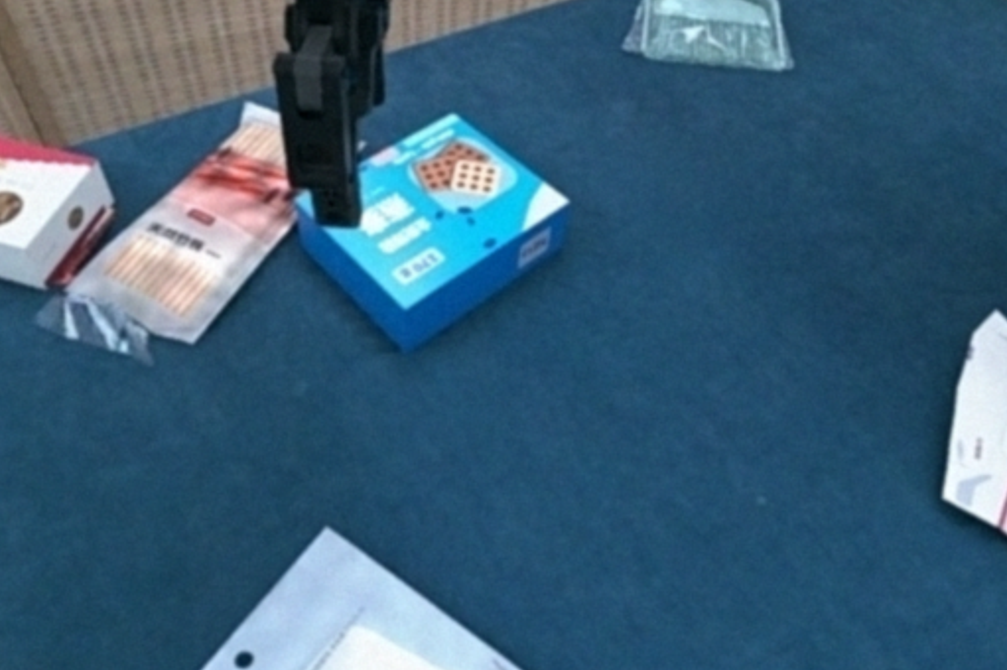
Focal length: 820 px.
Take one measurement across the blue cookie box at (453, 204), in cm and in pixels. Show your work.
Actual size ≈ 17.2 cm
Edge pixels: (340, 283), (517, 161)
Size in the image = √((517 - 340)² + (283 - 161)²) = 215 px
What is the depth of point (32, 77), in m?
1.289
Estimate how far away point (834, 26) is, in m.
0.884
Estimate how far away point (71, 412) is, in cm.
56.7
